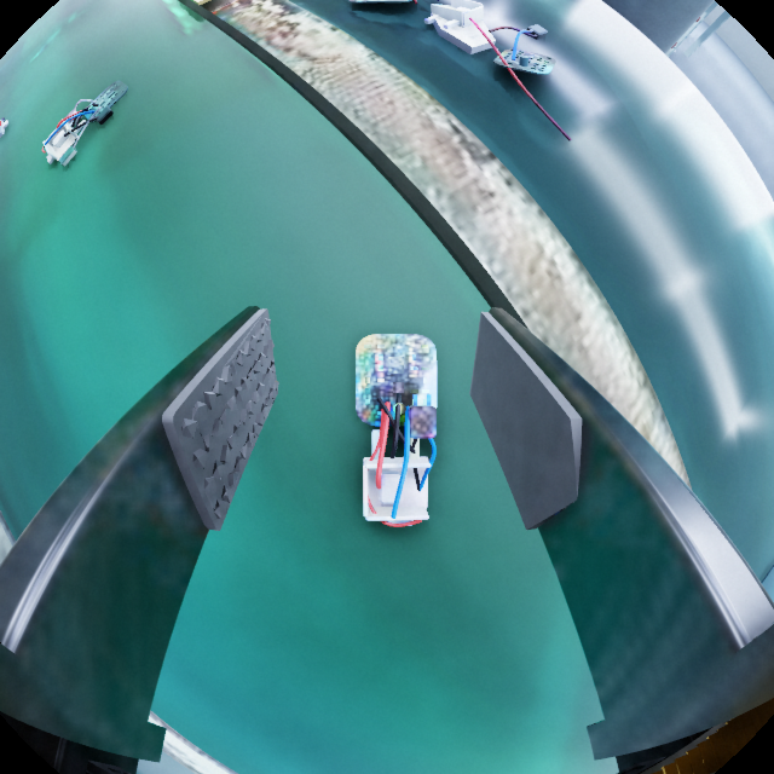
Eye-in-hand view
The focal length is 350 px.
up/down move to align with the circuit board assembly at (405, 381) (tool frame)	3.9 cm down.
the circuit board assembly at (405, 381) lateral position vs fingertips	1.3 cm to the right.
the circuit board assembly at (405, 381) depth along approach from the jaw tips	5.5 cm.
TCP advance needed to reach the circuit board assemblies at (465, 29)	16.4 cm.
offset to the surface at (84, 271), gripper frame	18.4 cm to the left / 2.5 cm up / 9.0 cm forward.
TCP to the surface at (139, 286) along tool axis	8.2 cm.
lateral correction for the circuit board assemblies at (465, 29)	6.2 cm to the right.
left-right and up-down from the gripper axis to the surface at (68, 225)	21.4 cm to the left / 6.0 cm up.
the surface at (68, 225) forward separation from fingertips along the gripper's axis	10.8 cm.
